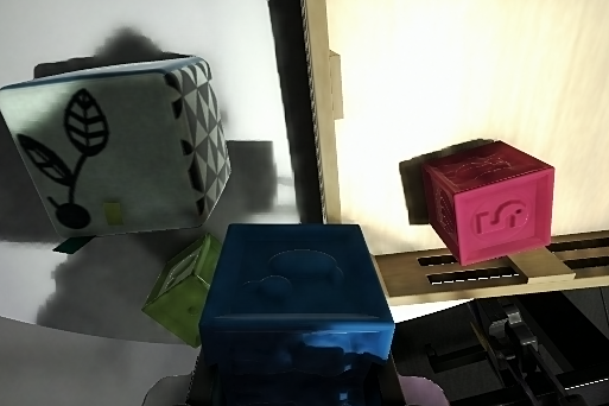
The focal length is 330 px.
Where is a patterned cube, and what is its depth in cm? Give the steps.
Location: (137, 114)
Edge pixels: (99, 67), (134, 233)
Apparent size = √((134 − 99)² + (233 − 67)²) = 170 px
Real size ≈ 7.9 cm
Distance from the camera = focal length × real size / apparent size = 330 × 7.9 / 170 = 15.3 cm
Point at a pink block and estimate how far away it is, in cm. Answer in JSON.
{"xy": [470, 196], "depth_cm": 18.8}
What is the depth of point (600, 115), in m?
0.21
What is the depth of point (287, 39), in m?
0.20
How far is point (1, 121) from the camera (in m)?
0.22
